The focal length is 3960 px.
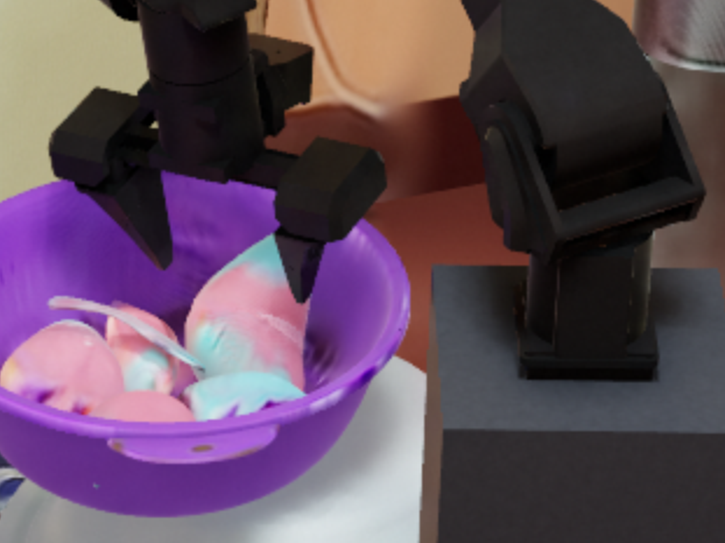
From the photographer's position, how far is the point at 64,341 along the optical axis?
2227 mm

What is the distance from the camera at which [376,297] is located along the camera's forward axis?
7.360 feet

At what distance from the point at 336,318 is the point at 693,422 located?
0.499 metres

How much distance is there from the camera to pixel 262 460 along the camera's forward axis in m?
2.141

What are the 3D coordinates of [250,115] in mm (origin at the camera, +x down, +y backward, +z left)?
(-85, -2158, 61)

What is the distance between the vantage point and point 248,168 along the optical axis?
2.172m

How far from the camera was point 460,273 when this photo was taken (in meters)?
1.918

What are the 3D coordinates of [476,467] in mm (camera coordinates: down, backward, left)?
(90, -1819, -53)

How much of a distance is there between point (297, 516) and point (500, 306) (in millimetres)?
350

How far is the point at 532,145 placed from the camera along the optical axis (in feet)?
5.874

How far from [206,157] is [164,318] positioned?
0.647ft

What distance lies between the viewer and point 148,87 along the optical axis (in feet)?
7.055

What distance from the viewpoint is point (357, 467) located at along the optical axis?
224.9 centimetres

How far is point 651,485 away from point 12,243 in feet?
1.897

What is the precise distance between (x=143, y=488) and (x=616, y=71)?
0.458 metres

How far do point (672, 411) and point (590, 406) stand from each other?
38 mm

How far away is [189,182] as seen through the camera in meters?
2.312

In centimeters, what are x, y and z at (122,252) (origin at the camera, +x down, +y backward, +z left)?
(-1.1, -232.4, 14.1)
